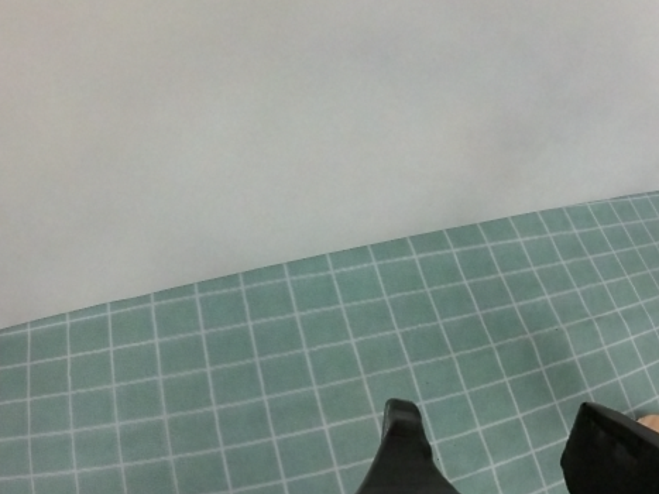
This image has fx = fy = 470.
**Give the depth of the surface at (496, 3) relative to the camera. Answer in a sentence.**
The camera is 0.297 m from the surface at (496, 3).

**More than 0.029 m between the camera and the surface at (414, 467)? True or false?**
true

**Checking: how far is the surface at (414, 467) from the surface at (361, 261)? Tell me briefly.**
Somewhere around 0.435 m.

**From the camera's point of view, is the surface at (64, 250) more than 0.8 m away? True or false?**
false

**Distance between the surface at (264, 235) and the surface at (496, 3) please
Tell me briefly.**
About 0.287 m.

